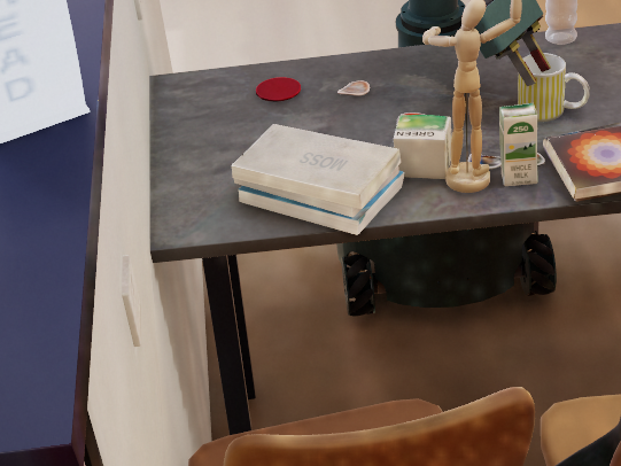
- Please tell me the depth of the dark flower book at pixel (597, 173) as seen from the camera. Answer in cm. Round it.
- About 213 cm.
- Please tell me the depth of the sign at pixel (28, 21) as seen from the camera. Answer in cm. Round it.
- About 157 cm.
- Please tell me the depth of the red coaster at pixel (280, 85) as seen from the camera. Answer in cm. Round it.
- About 253 cm.
- Please tell me the depth of the pale book at pixel (347, 165) as seen from the camera. Answer in cm. Round it.
- About 215 cm.
